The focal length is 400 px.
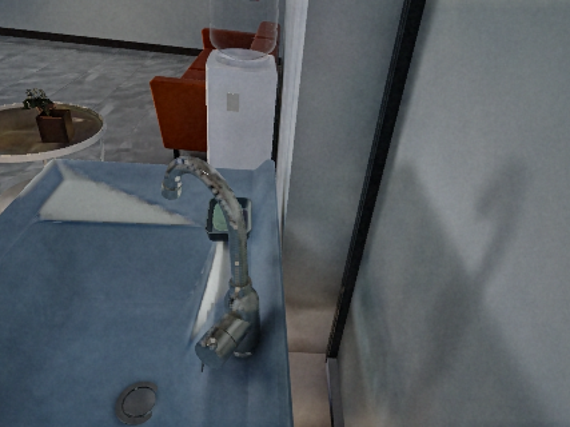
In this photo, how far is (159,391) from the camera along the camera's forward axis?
2.152 ft

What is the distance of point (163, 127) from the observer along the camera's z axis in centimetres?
238.5

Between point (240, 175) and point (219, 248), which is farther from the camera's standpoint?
point (240, 175)

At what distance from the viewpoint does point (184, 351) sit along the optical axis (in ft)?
2.295

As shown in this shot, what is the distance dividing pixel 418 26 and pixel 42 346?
760mm

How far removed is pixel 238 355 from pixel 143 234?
35.4cm

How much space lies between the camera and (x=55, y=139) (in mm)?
1789

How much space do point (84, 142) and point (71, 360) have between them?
1.347m

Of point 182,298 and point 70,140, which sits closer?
point 182,298

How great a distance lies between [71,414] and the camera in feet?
2.010

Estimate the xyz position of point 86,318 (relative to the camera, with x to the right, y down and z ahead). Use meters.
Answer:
(-0.360, 0.190, 0.749)

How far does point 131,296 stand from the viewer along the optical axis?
2.598ft

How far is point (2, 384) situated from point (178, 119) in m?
1.934

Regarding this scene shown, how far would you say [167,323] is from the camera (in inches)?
30.11

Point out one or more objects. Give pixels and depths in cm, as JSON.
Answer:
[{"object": "brown square container", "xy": [63, 122], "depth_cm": 175.2}, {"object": "small potted plant", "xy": [40, 102], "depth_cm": 172.2}, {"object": "chrome tap lever", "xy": [216, 354], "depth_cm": 48.0}]

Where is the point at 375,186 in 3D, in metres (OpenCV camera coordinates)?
(0.156, -0.047, 0.688)

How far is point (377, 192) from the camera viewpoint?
69.6 cm

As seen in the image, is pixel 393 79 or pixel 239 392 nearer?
pixel 239 392
